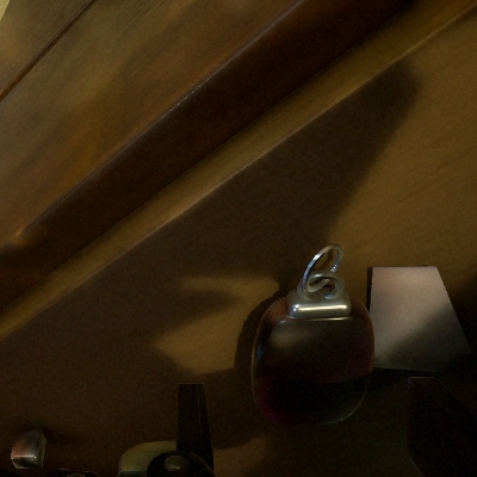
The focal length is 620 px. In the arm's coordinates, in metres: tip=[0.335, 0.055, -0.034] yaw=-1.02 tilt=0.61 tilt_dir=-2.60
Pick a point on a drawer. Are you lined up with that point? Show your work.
Drawer: pixel (106, 92)
Spot straight below the gripper: (299, 384)
Error right in the picture ≈ -0.052 m
Error up in the picture ≈ 0.055 m
Picture right, in the arm's axes = (cos(yaw), sin(yaw)) = (cos(-1.02), sin(-1.02)) = (0.523, -0.852)
Picture up, in the arm's axes = (-sin(yaw), cos(yaw)) = (0.852, 0.523)
Move = error right × picture right + error up × picture up = -0.052 × (0.523, -0.852) + 0.055 × (0.852, 0.523) = (0.020, 0.073) m
New position = tip + move = (0.335, 0.055) + (0.020, 0.073) = (0.355, 0.128) m
Distance to move = √(0.020² + 0.073²) = 0.076 m
Lined up (within 0.02 m)? 0.076 ≥ 0.02, so no
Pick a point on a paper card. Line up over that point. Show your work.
Paper card: pixel (415, 303)
Spot straight below the gripper: (299, 384)
Error right in the picture ≈ 0.030 m
Error up in the picture ≈ 0.019 m
Picture right, in the arm's axes = (cos(yaw), sin(yaw)) = (cos(-1.02), sin(-1.02)) = (0.523, -0.852)
Picture up, in the arm's axes = (-sin(yaw), cos(yaw)) = (0.852, 0.523)
Move = error right × picture right + error up × picture up = 0.030 × (0.523, -0.852) + 0.019 × (0.852, 0.523) = (0.032, -0.016) m
New position = tip + move = (0.335, 0.055) + (0.032, -0.016) = (0.367, 0.039) m
Distance to move = √(0.032² + (-0.016)²) = 0.036 m
Lined up before the move (within 0.02 m)? 0.036 ≥ 0.02, so no
